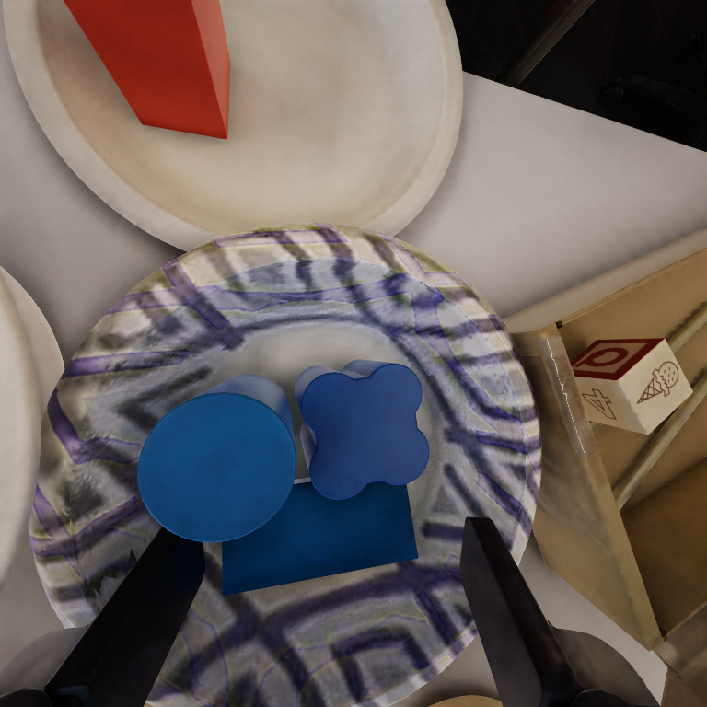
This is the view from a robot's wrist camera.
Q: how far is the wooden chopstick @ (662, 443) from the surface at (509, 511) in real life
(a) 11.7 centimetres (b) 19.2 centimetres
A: (a)
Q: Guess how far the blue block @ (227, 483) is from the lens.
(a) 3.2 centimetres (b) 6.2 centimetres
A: (b)
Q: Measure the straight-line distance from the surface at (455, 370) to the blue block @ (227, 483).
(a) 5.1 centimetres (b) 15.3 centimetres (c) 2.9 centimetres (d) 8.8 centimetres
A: (d)
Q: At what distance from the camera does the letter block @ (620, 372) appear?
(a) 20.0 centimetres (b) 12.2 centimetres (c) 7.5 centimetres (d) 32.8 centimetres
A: (b)
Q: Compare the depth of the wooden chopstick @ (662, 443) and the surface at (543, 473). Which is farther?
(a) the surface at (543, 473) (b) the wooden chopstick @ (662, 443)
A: (b)
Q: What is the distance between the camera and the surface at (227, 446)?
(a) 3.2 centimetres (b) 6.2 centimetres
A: (b)
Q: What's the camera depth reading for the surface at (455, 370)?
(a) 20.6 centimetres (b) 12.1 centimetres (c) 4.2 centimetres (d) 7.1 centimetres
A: (b)
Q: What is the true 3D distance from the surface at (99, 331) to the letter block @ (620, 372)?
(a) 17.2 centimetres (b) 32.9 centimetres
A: (a)
